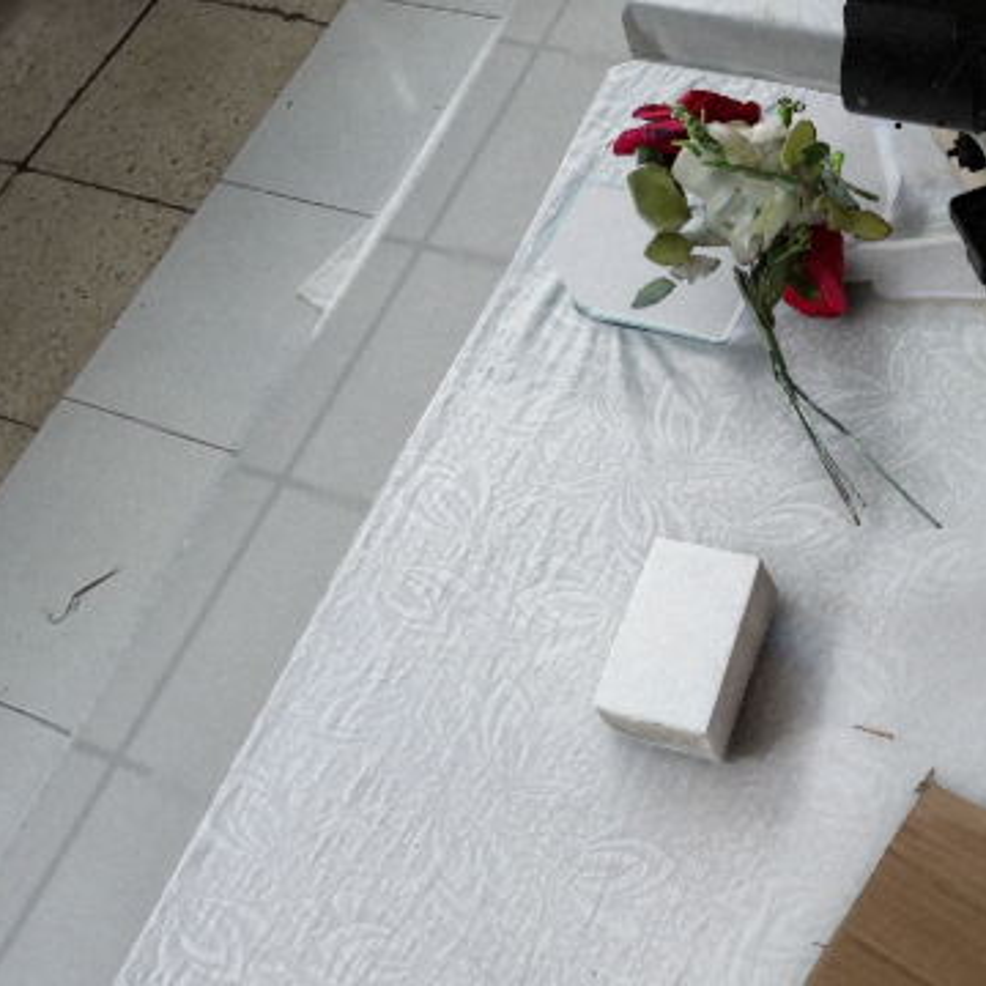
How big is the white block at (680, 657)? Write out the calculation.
Physical size: about 10.4 cm
Endpoints: (652, 744), (717, 550)
Size in the image = sqrt((717 - 652)^2 + (744 - 550)^2) = 205 px
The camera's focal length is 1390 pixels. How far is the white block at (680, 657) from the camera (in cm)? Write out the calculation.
Distance from the camera = focal length * physical size / size in the image = 1390 * 10.4 / 205 = 70.5 cm
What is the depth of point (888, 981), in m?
0.622
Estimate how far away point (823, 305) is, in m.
0.815
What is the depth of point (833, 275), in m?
0.810
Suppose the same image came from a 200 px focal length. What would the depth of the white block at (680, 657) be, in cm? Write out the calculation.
Distance from the camera = focal length * physical size / size in the image = 200 * 10.4 / 205 = 10.1 cm
